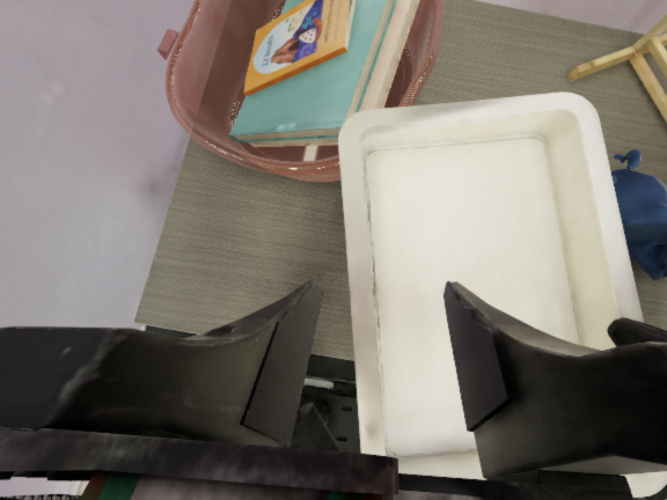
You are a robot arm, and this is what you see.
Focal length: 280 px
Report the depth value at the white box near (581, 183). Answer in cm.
Its depth is about 17.6 cm.
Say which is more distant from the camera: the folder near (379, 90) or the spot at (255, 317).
The folder near (379, 90), I'd say.
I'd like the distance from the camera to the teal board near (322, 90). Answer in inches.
14.8 in from the camera.
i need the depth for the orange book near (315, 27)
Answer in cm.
Its depth is about 41.1 cm.
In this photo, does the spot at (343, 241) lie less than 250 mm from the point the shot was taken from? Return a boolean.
false
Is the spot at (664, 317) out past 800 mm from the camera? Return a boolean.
false
